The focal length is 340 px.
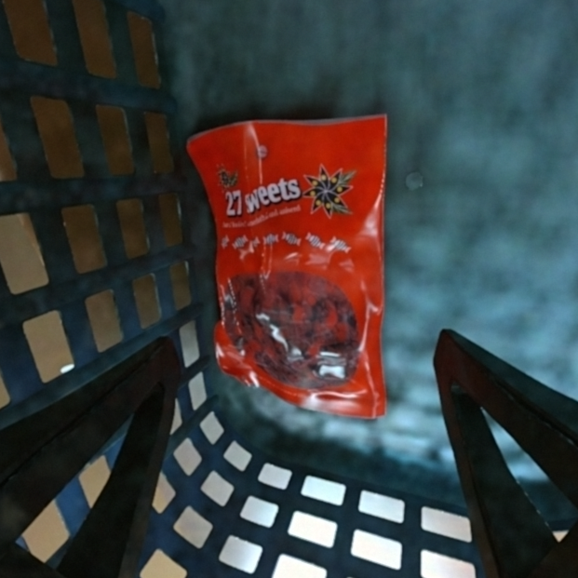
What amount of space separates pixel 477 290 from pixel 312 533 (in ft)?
0.918

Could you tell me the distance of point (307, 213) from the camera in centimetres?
15.6

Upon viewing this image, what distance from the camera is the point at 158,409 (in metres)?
0.089

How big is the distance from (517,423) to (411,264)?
4.52 inches

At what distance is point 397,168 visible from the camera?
15.2cm

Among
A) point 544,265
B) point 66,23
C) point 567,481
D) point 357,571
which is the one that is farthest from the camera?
point 357,571

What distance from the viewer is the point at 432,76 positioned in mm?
135

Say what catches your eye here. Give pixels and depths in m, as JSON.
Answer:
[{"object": "red snack bag", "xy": [311, 304], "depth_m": 0.174}]

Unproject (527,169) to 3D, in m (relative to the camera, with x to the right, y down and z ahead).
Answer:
(0.099, -0.049, 0.134)

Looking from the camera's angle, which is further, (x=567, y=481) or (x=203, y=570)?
(x=203, y=570)

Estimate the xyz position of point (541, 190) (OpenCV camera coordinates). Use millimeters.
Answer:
(106, -41, 135)

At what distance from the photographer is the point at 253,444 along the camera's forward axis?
0.758 ft

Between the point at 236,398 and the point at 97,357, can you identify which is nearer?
the point at 97,357

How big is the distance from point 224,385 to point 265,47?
0.194m

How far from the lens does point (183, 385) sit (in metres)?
0.200

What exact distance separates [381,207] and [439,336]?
71 mm

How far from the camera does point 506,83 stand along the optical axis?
12.7cm

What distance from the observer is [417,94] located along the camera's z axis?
0.139m
